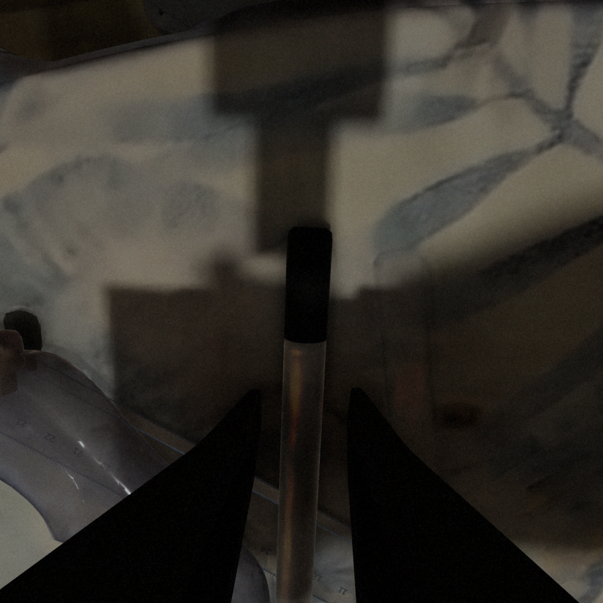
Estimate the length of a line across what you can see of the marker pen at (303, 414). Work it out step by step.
Physical span ≈ 1.2 cm
Endpoints: (281, 414), (322, 415)
Span in pixels = √((322 − 281)² + (415 − 414)²) = 41 px
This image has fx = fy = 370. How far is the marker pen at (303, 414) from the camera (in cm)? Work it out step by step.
Distance from the camera = focal length × physical span / span in pixels = 370 × 1.2 / 41 = 10.8 cm
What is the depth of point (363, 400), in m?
0.096
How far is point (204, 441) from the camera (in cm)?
7.7
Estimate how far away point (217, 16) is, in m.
0.158
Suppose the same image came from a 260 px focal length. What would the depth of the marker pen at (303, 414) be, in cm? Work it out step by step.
Distance from the camera = focal length × physical span / span in pixels = 260 × 1.2 / 41 = 7.6 cm
